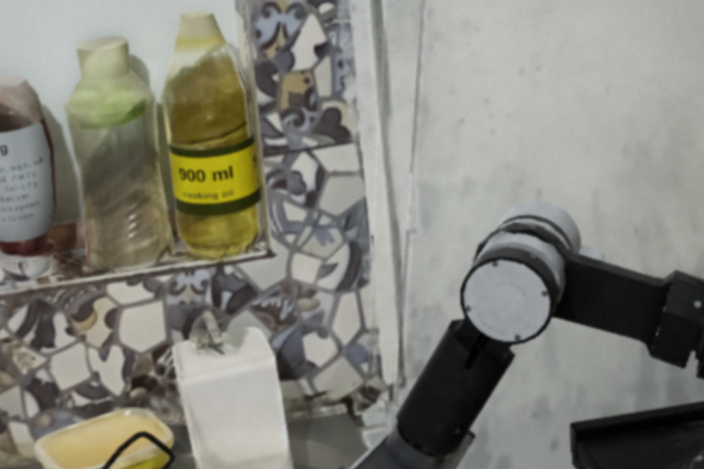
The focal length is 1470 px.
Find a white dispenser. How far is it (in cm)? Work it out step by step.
Position in the image: (220, 387)
Opposite edges: (184, 413), (281, 398)
Size in the image = √((281 − 184)² + (413 − 398)²) = 98 px
Real size ≈ 9.1 cm
Distance from the camera = focal length × real size / size in the image = 1470 × 9.1 / 98 = 136.5 cm
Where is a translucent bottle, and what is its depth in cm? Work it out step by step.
Position in the image: (126, 167)
Opposite edges: (107, 84), (131, 268)
Size in the image = √((131 − 107)² + (268 − 84)²) = 186 px
Real size ≈ 18.2 cm
Distance from the camera = focal length × real size / size in the image = 1470 × 18.2 / 186 = 143.8 cm
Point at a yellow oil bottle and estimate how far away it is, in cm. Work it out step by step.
Position in the image: (230, 206)
Opposite edges: (197, 26), (224, 257)
Size in the image = √((224 − 197)² + (257 − 26)²) = 233 px
Real size ≈ 22.5 cm
Distance from the camera = focal length × real size / size in the image = 1470 × 22.5 / 233 = 142.0 cm
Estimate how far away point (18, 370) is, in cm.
143.8
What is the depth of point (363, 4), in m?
1.371
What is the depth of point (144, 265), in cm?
142.9
